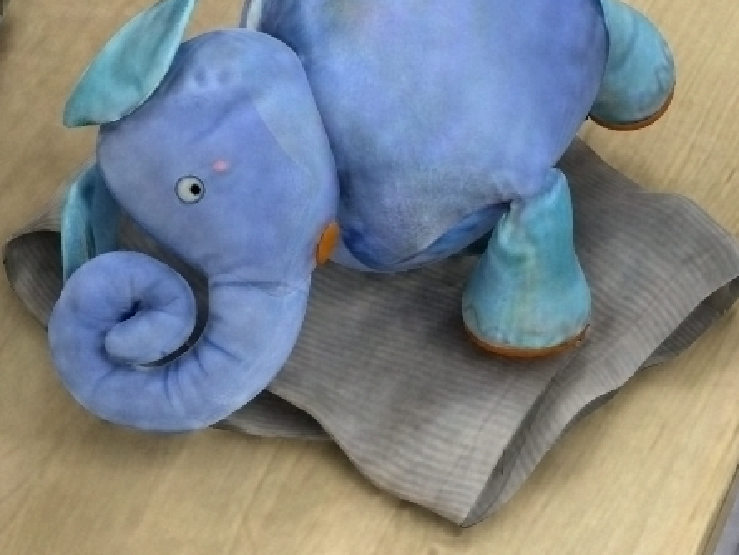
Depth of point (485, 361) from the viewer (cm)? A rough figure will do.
Close to 88 centimeters.
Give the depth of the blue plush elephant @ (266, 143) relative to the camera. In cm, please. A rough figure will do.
The blue plush elephant @ (266, 143) sits about 82 centimeters away.
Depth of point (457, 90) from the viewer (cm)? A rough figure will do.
Depth: 83 centimeters.
